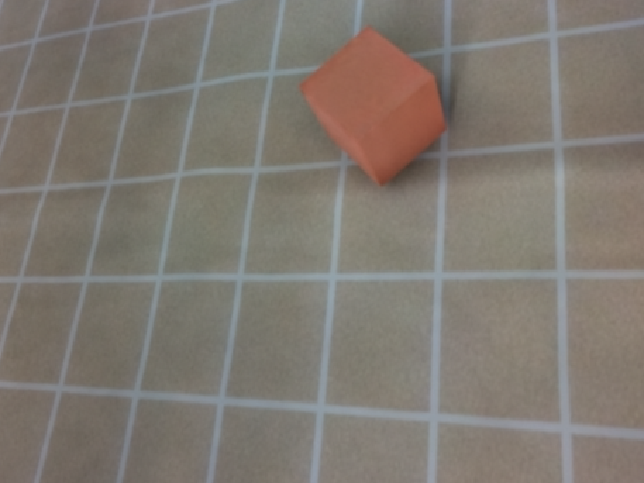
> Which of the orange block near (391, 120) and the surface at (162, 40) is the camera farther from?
surface at (162, 40)
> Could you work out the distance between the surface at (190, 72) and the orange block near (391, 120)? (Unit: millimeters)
127
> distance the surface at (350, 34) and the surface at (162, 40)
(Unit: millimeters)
102
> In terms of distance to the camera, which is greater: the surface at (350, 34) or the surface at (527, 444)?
surface at (350, 34)
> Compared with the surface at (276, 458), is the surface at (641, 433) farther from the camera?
no
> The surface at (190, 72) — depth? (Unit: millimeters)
294
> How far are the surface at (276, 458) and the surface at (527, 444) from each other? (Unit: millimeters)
82
